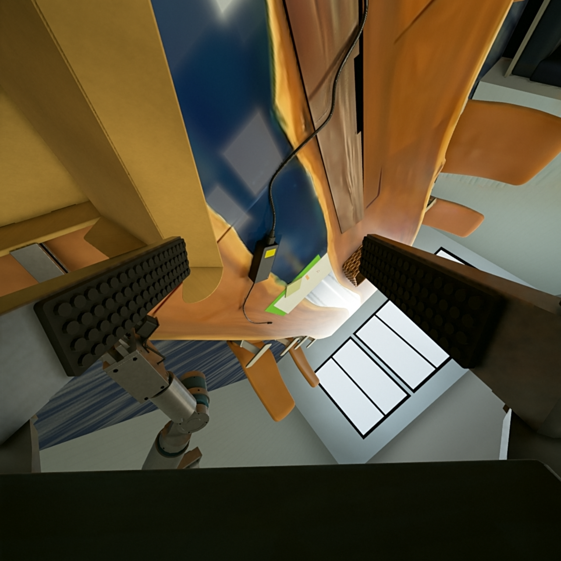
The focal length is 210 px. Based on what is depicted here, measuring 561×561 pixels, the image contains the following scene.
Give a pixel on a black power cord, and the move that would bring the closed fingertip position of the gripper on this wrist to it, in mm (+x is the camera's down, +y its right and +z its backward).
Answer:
(354,41), offset (-323, 110, -175)

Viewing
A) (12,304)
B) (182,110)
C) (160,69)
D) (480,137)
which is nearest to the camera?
(12,304)

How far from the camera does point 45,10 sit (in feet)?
0.261

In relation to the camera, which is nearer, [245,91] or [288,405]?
[245,91]

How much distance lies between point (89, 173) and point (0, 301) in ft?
0.587

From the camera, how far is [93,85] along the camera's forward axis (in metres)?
0.097

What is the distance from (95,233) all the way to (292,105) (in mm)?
338

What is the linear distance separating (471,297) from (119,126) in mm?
164

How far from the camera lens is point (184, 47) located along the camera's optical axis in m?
0.223

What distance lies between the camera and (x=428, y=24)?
0.413 meters

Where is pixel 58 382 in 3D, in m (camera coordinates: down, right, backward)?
(0.023, -0.051, -0.049)

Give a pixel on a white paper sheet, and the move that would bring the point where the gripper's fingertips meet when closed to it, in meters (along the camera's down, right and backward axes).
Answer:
(306, 282), offset (0.030, 0.115, -0.780)

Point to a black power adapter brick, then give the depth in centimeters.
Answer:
(261,266), 54.0 centimeters

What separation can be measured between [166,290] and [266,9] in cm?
35.3

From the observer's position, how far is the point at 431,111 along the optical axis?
2.112ft

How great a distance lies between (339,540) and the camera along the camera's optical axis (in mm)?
13

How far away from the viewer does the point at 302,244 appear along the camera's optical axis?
67.0 centimetres

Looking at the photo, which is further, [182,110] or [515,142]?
[515,142]

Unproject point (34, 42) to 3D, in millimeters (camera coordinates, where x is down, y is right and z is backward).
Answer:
(-105, -109, -94)

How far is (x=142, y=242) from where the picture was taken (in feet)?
0.698
